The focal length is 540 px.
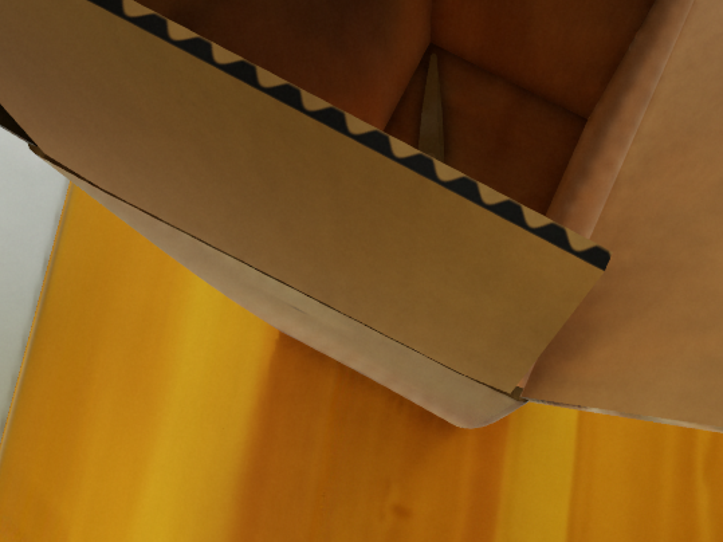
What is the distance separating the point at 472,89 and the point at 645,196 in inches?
11.33

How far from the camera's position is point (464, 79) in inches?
15.05

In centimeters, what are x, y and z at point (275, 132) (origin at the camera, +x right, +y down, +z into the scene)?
(-1.0, -1.7, 7.8)

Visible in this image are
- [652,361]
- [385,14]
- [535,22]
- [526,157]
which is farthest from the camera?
[526,157]

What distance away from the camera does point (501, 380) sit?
10.9 cm

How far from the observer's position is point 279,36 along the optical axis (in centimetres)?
21.4

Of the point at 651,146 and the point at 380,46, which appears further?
the point at 380,46

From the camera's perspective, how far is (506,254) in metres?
0.07

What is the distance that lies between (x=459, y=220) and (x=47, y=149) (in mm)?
105

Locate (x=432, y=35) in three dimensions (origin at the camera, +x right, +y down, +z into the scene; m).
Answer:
(0.052, -0.154, 0.386)

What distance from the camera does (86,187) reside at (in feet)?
0.48

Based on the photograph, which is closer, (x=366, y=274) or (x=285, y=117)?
(x=285, y=117)

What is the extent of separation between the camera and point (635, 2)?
276 millimetres

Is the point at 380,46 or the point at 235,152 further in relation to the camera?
the point at 380,46

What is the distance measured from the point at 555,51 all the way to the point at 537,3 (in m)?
0.03

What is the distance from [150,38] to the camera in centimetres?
7.6

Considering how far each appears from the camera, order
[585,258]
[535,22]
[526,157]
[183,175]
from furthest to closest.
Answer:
[526,157] → [535,22] → [183,175] → [585,258]

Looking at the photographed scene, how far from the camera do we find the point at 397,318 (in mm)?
110

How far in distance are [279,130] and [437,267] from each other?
0.03m

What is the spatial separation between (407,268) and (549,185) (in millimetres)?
295

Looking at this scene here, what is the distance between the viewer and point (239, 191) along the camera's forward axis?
10.0cm

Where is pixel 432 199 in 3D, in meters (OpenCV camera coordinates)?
(0.010, -0.009, 0.070)

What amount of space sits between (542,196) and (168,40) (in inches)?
12.31
